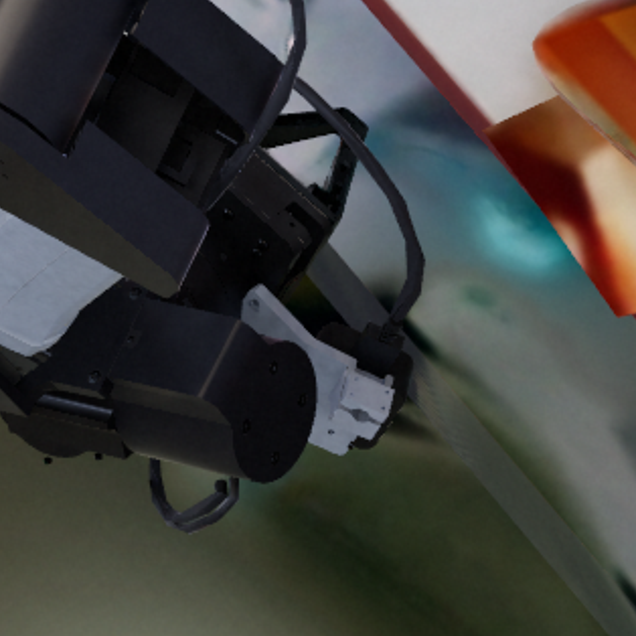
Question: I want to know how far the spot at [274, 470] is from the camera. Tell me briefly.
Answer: 6.7 ft or so.

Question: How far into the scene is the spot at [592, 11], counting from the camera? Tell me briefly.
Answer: About 6.7 ft from the camera.

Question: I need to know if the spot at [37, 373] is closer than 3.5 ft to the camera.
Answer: no

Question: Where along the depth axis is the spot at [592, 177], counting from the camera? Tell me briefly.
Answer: Roughly 6.6 ft from the viewpoint.

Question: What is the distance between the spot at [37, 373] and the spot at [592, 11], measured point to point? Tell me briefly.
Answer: The distance is about 0.9 ft.

